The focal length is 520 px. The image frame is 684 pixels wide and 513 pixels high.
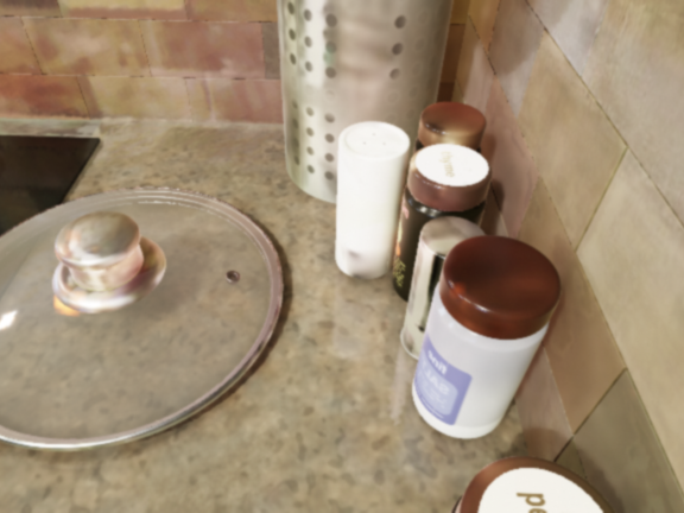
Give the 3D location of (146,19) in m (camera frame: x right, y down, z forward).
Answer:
(-0.150, -0.182, 0.392)

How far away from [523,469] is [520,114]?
18.5cm

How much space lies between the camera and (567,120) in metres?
0.217

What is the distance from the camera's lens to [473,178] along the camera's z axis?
0.251m

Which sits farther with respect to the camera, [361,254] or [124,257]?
[361,254]

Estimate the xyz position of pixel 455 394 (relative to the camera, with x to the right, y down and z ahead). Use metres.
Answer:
(0.049, 0.060, 0.226)

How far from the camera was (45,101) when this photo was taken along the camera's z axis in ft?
1.442

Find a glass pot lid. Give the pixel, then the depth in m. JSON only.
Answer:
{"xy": [96, 285], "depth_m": 0.267}

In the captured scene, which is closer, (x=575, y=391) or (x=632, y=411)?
(x=632, y=411)

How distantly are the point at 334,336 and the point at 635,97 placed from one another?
185mm

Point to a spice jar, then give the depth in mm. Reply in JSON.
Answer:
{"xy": [368, 239], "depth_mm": 299}

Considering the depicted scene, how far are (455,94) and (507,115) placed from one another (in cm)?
14.2

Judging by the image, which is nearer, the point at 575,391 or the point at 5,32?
the point at 575,391

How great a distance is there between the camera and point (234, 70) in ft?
1.378

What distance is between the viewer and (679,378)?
14.3 cm

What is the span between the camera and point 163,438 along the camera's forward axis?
0.808 feet

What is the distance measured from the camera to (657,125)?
6.16 inches

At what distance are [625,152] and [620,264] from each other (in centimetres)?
3.7

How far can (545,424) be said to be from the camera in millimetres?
229
